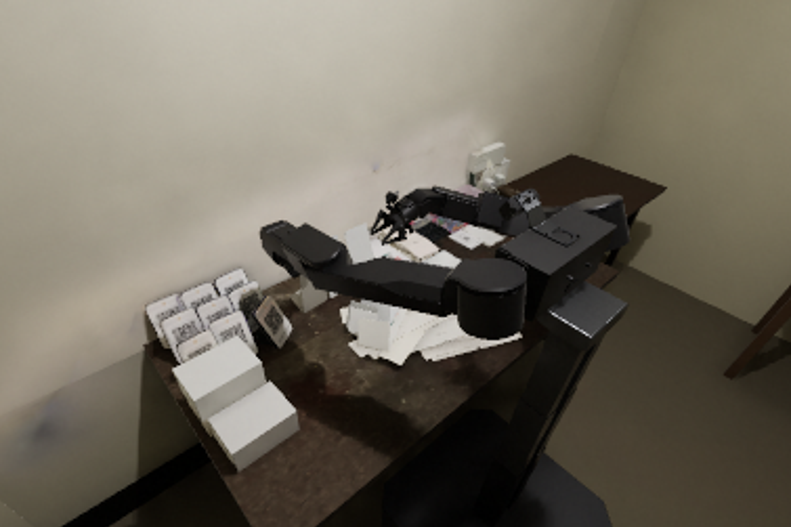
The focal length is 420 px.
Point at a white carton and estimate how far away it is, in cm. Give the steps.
Position in the image: (215, 370)
Opposite edges: (206, 351), (236, 401)
Size in the image = sqrt((236 - 206)**2 + (401 - 351)**2) = 58 px
Real size ~ 14.8 cm
Distance = focal length * real size / size in the image = 420 * 14.8 / 58 = 107.2 cm
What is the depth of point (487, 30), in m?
1.611
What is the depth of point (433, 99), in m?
1.609
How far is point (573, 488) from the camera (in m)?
1.501
